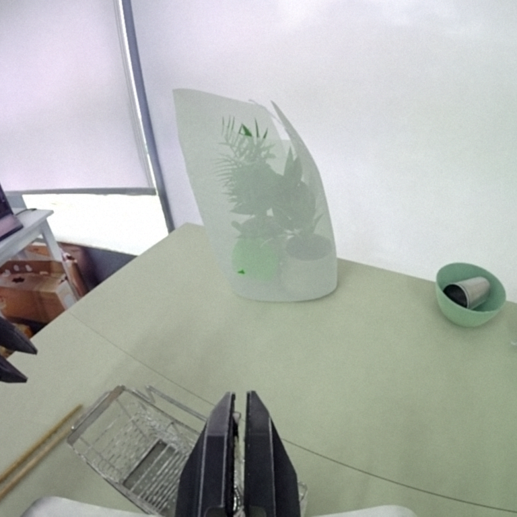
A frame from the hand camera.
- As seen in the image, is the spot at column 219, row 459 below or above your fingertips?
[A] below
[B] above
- A
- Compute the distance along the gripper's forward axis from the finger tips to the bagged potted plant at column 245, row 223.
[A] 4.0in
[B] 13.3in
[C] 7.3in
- B
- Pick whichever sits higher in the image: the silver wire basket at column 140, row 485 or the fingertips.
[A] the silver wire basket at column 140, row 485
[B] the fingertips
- B
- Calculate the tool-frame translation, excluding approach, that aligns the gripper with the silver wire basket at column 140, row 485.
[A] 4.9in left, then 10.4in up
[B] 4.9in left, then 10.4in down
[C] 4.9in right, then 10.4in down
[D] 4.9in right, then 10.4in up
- B
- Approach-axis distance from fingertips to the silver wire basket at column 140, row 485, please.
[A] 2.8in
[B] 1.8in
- A
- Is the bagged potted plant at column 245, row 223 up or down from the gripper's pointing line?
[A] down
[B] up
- A
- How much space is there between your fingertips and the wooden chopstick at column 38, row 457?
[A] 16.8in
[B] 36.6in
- A
